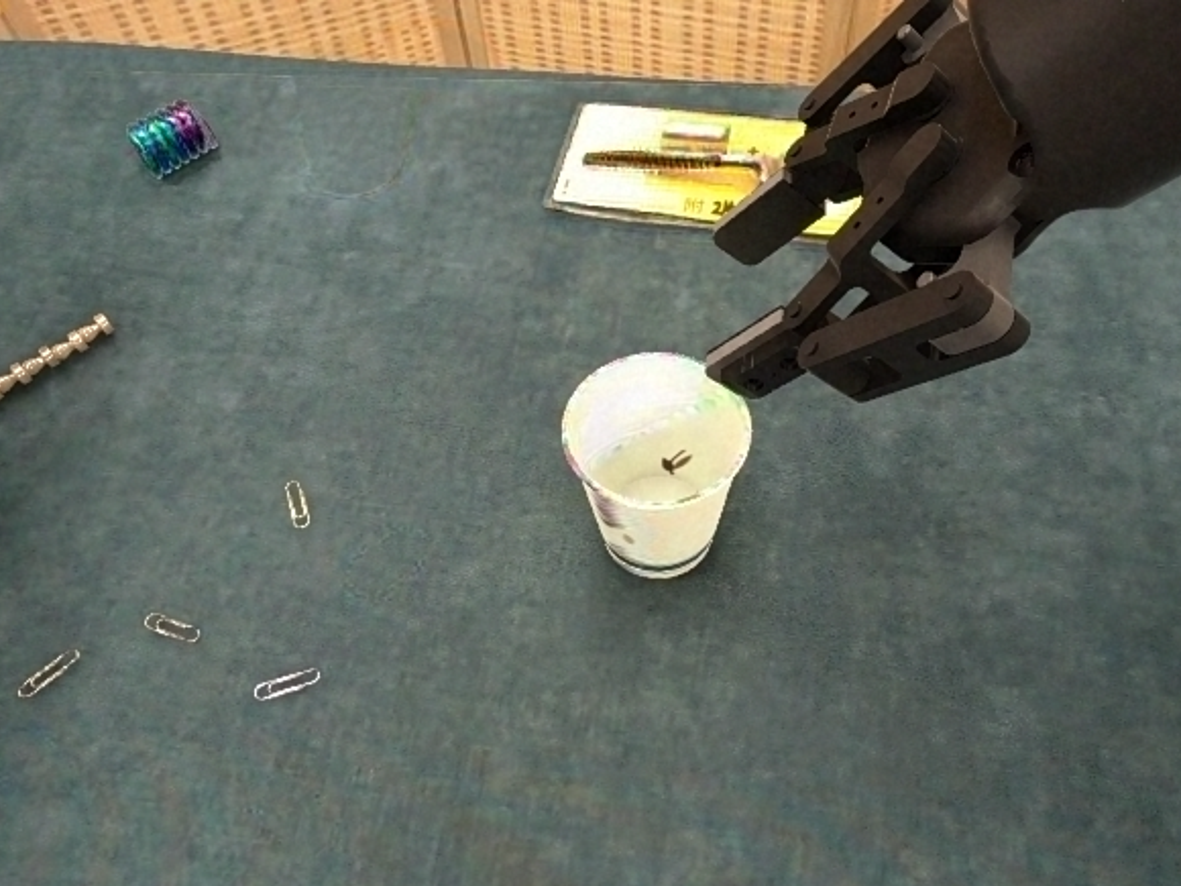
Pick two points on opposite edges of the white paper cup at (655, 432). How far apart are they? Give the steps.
Real size ≈ 9.5 cm
Endpoints: (608, 549), (686, 356)
Apparent size = √((686 − 608)² + (549 − 356)²) = 208 px
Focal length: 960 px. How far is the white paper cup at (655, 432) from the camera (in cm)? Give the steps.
Distance = focal length × real size / apparent size = 960 × 9.5 / 208 = 43.8 cm
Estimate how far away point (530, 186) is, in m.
0.599
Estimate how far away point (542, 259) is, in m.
0.566
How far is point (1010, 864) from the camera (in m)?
0.383
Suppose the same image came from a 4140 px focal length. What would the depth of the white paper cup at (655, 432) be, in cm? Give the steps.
Distance = focal length × real size / apparent size = 4140 × 9.5 / 208 = 189.1 cm
